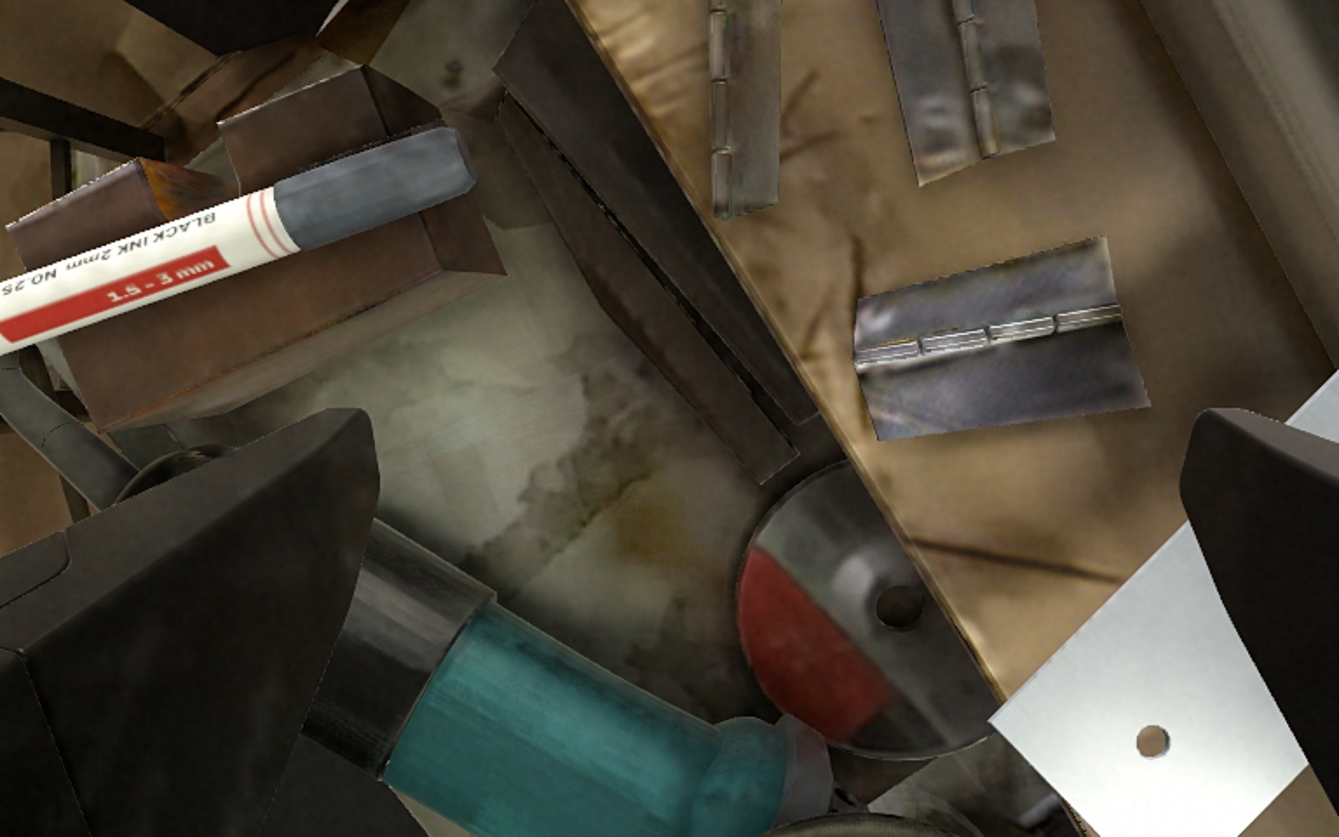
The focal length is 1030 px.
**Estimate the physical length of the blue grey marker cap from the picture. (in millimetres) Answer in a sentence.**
It's 47 millimetres long.

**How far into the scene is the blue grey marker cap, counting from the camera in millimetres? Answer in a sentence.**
It's roughly 244 millimetres from the lens.

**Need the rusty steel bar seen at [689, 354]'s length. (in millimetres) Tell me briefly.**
around 134 millimetres

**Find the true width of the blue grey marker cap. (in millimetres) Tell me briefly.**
21 millimetres wide.

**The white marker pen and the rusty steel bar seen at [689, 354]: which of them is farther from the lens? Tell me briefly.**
Looks like the rusty steel bar.

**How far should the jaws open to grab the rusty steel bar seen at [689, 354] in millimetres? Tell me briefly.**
Something like 19 millimetres.

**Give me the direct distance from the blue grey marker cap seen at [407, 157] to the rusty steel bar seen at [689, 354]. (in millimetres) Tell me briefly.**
Just about 106 millimetres.

